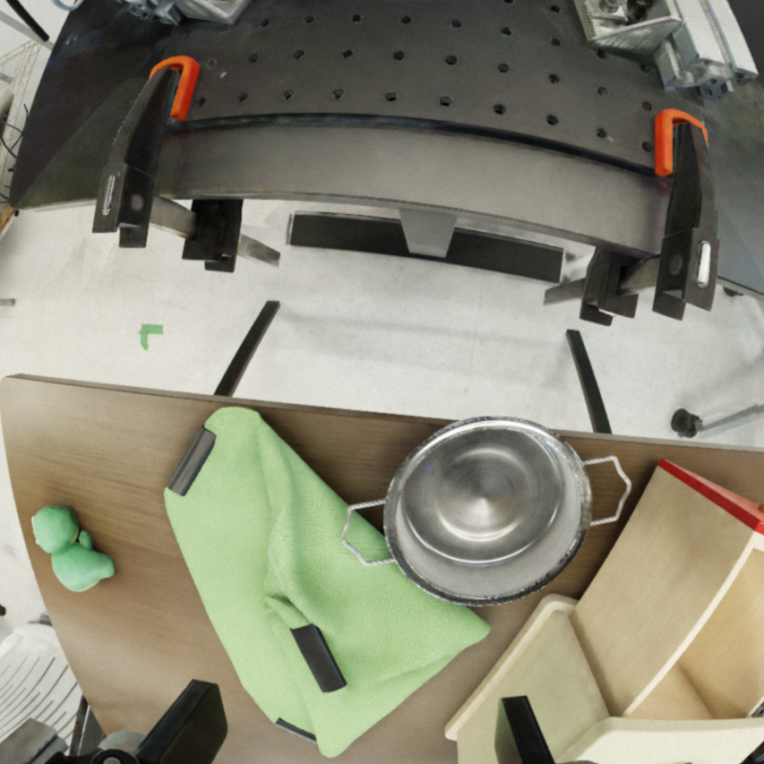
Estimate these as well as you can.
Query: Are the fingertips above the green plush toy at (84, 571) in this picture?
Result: no
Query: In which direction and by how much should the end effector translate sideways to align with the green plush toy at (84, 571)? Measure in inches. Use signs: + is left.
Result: +8.2
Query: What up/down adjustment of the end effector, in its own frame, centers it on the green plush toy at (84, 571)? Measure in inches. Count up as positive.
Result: -1.1
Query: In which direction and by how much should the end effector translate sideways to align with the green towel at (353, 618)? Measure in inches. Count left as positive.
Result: +0.7
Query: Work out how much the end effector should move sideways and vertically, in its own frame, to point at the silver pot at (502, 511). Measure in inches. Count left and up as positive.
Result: [-2.6, +1.3]
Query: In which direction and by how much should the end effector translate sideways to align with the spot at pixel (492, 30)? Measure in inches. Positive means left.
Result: -2.2
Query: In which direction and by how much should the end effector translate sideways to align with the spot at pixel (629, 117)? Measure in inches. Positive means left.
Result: -4.9
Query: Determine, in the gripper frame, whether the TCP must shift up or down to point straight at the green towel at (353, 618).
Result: down
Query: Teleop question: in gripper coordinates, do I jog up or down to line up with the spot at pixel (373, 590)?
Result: down
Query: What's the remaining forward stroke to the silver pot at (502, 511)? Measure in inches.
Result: 4.5
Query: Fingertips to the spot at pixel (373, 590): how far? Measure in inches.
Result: 4.5
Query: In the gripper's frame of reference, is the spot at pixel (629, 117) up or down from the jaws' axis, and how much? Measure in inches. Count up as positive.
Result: +9.1
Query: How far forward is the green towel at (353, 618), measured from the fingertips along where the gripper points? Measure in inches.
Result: 4.9
